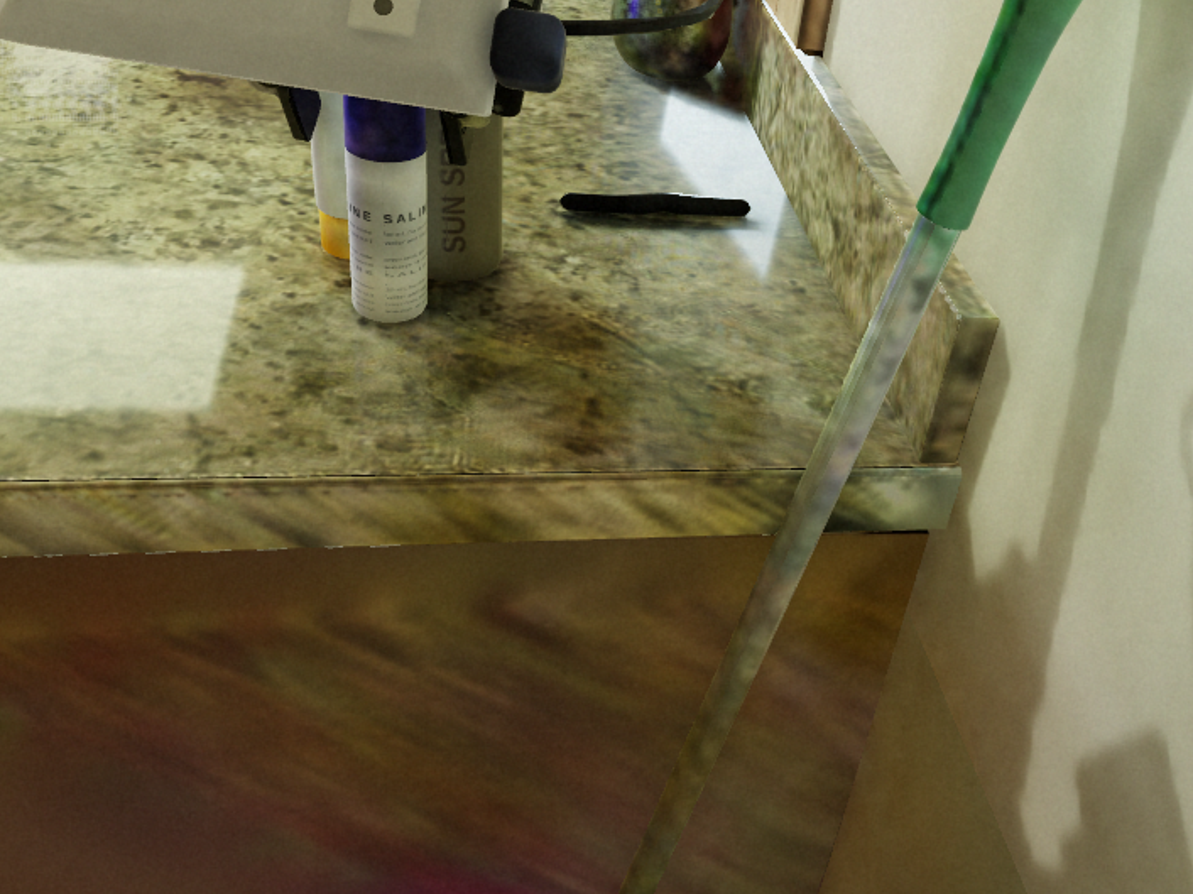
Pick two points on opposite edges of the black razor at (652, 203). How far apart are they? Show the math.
Actual size ≈ 11.2 cm
Endpoints: (559, 201), (750, 206)
Apparent size = √((750 - 559)² + (206 - 201)²) = 191 px
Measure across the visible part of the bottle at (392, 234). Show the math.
Actual size ≈ 3.4 cm
Endpoints: (350, 236), (427, 234)
Apparent size = √((427 - 350)² + (236 - 234)²) = 77 px
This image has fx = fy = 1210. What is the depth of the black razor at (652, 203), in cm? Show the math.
Distance from the camera = focal length × actual size / apparent size = 1210 × 11.2 / 191 = 71.0 cm
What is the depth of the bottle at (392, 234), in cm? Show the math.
Distance from the camera = focal length × actual size / apparent size = 1210 × 3.4 / 77 = 53.4 cm
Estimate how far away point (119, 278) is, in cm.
57.4
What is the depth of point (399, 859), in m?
0.653
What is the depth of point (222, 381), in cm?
52.2
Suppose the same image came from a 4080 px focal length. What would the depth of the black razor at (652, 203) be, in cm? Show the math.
Distance from the camera = focal length × actual size / apparent size = 4080 × 11.2 / 191 = 239.2 cm
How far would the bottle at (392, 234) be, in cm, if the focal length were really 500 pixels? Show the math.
Distance from the camera = focal length × actual size / apparent size = 500 × 3.4 / 77 = 22.1 cm
